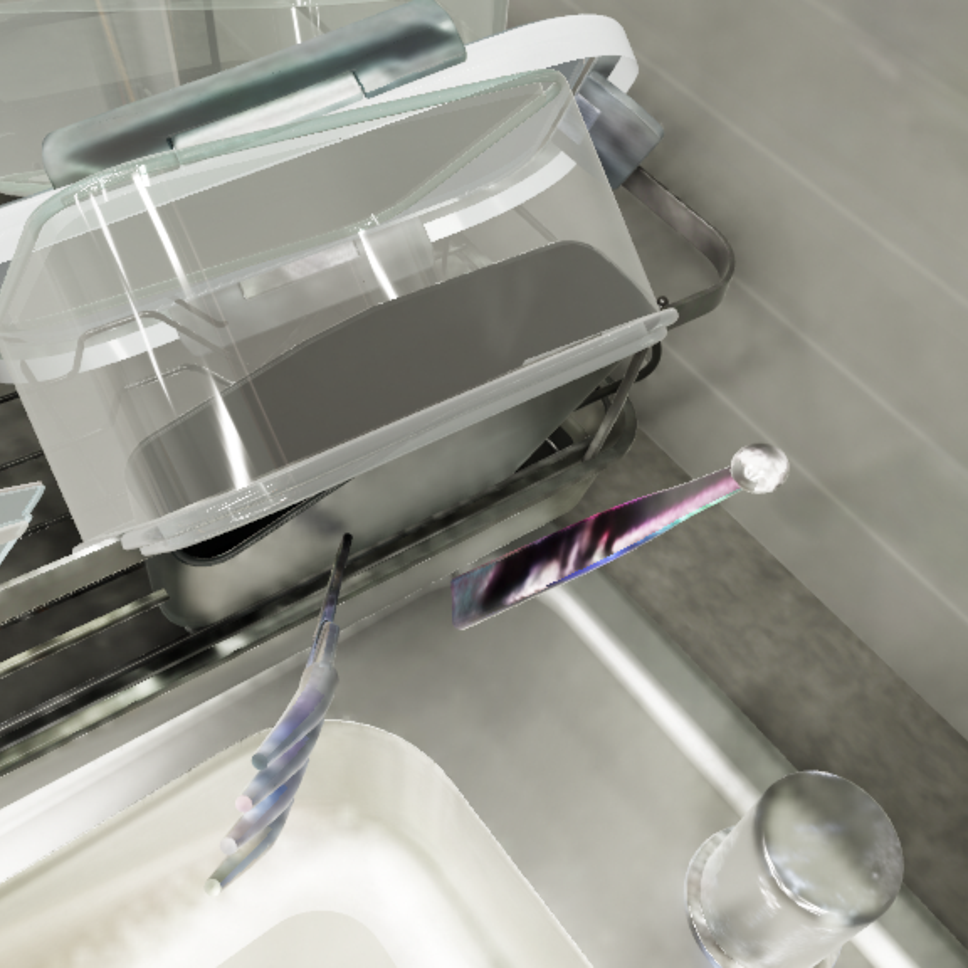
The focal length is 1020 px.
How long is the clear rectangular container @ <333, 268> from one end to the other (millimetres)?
150 mm
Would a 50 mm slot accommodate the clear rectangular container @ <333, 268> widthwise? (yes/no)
no
